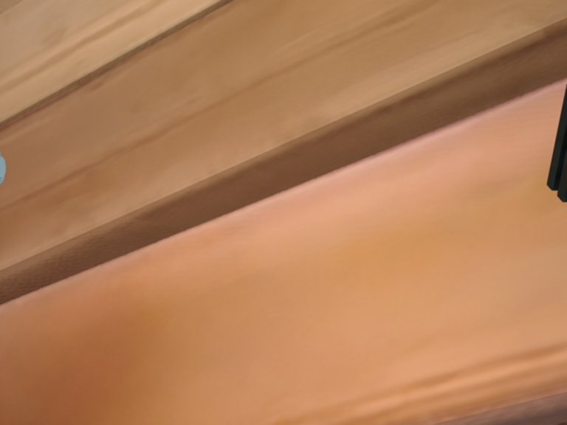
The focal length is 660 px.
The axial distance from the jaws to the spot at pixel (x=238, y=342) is four inches.
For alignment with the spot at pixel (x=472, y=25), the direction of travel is right.
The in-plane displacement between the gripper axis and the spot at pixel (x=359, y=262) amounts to one inch to the right and three inches down.
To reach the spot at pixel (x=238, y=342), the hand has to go left.
